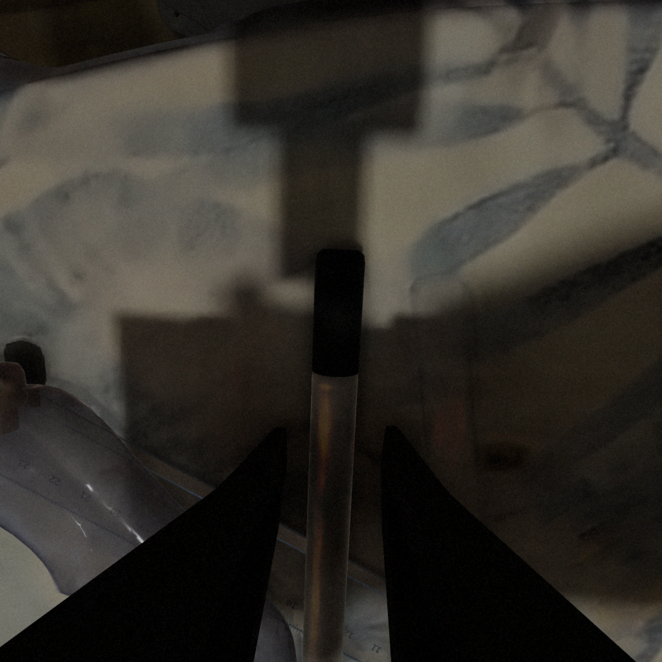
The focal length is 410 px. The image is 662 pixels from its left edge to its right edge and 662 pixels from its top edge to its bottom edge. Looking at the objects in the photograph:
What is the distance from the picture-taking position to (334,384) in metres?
0.100

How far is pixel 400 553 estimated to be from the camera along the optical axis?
90 millimetres

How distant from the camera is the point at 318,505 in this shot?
106 mm

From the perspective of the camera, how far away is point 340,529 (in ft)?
0.352

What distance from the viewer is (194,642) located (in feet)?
0.166

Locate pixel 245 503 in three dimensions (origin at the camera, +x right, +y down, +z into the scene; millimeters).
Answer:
(-15, 30, 72)

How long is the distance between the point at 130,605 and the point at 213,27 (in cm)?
19.4

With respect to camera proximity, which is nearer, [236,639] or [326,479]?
[236,639]

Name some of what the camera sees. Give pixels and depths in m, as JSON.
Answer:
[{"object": "marker pen", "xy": [328, 578], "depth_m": 0.109}]

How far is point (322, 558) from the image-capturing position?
0.354ft

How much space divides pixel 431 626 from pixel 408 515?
0.094 feet

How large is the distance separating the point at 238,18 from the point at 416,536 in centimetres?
18.6

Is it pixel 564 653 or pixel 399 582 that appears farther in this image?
pixel 399 582

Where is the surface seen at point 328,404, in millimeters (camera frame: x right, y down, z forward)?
(-1, 18, 101)

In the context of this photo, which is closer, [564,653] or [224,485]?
[564,653]

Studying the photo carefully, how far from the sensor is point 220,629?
0.274 feet

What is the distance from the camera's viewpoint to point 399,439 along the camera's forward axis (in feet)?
0.316

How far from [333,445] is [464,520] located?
0.042 meters
